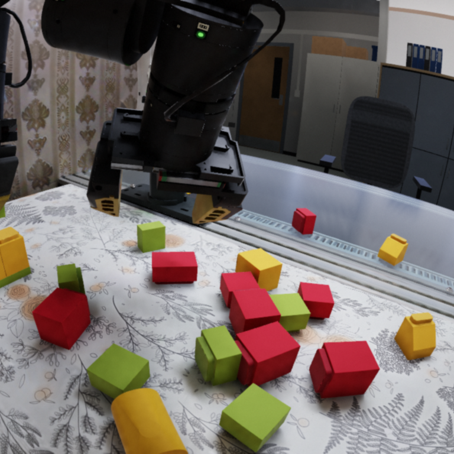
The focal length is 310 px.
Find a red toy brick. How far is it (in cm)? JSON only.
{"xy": [264, 360], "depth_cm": 19.6}
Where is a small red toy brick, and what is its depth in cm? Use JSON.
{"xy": [300, 220], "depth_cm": 45.6}
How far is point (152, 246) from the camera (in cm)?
38.8
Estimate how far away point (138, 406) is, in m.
0.157
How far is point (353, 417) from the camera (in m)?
0.177
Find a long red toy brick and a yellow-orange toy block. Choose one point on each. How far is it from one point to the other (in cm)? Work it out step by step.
Long red toy brick: pixel (182, 271), depth: about 31.9 cm
Yellow-orange toy block: pixel (149, 429), depth: about 14.2 cm
Gap in the image plane: about 6.5 cm
Depth gap = 31.9 - 14.2 = 17.7 cm
Distance = sqrt(gap in the image plane^2 + depth gap^2) = sqrt(6.5^2 + 17.7^2) = 18.9 cm
